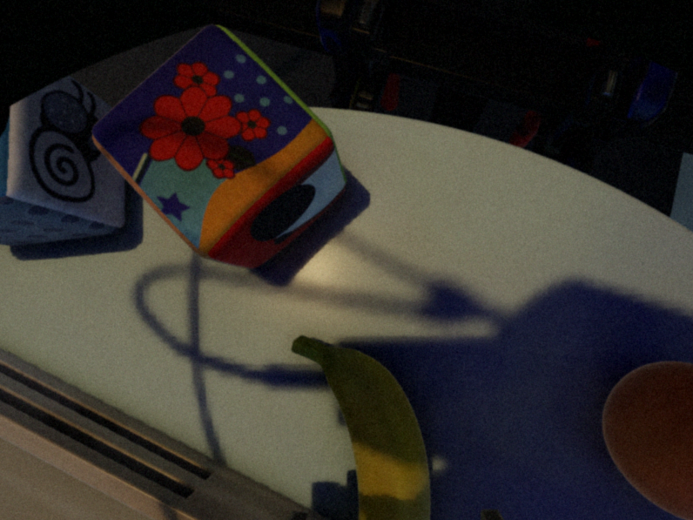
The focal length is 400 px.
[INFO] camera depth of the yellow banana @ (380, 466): 19.3 cm
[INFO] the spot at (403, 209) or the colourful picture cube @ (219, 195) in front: The colourful picture cube @ (219, 195)
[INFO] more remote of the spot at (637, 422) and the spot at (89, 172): The spot at (89, 172)
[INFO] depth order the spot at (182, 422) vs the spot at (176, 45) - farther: The spot at (176, 45)
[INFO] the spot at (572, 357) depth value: 22.4 cm
